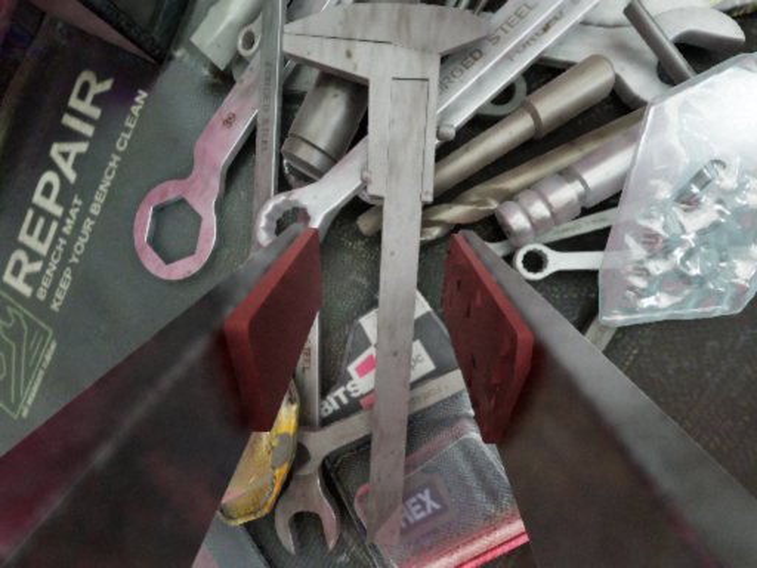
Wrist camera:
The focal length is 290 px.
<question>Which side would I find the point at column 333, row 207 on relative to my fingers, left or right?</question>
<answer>Going by the photo, left.</answer>
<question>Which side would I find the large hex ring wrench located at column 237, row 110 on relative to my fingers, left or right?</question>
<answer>Going by the photo, left.</answer>
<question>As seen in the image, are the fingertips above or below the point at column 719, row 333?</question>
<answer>The fingertips appear above the point at column 719, row 333 in the image.</answer>
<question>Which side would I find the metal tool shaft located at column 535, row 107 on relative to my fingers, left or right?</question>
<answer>Going by the photo, right.</answer>
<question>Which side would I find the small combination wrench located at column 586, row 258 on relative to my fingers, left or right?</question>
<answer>Going by the photo, right.</answer>
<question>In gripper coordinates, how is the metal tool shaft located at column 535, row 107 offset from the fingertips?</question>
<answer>In the end effector's own frame, reaching the metal tool shaft located at column 535, row 107 takes a move of 6.2 cm to the right, 4.2 cm up and 6.9 cm forward.</answer>
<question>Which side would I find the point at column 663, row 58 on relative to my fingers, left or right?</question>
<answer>Going by the photo, right.</answer>
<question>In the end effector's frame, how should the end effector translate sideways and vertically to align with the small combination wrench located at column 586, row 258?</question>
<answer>Go 8.5 cm to the right and 1.4 cm down.</answer>
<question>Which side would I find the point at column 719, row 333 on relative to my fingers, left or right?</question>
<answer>Going by the photo, right.</answer>
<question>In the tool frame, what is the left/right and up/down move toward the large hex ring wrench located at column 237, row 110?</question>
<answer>The alignment correction needed for the large hex ring wrench located at column 237, row 110 in gripper coordinates is 7.9 cm to the left and 4.3 cm up.</answer>
